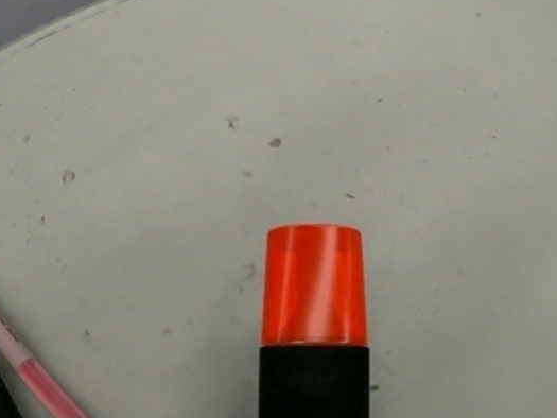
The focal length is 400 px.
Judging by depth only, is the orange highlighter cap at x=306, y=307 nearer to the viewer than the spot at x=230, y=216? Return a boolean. True
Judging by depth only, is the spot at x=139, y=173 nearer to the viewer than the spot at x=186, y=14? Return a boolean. True
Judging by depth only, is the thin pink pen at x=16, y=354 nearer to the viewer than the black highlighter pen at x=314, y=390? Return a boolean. False
